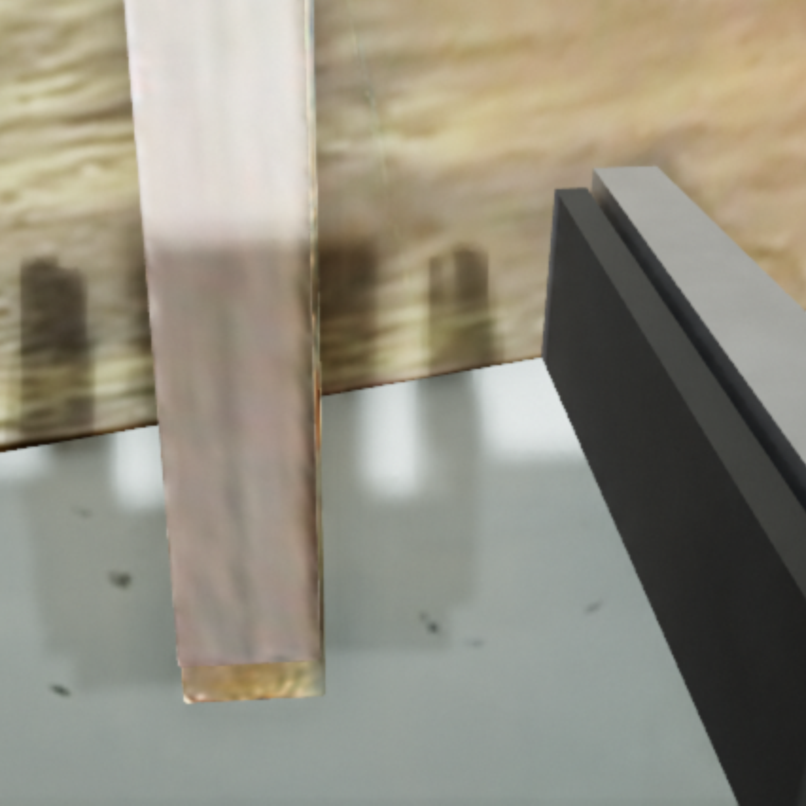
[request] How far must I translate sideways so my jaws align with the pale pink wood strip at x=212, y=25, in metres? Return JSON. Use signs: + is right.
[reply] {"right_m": -0.003}
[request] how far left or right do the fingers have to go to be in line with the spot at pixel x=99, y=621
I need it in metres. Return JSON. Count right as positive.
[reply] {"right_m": -0.026}
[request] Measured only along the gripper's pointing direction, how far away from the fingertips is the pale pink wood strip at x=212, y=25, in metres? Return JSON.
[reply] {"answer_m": 0.062}
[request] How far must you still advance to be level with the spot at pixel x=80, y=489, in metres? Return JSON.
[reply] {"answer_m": 0.091}
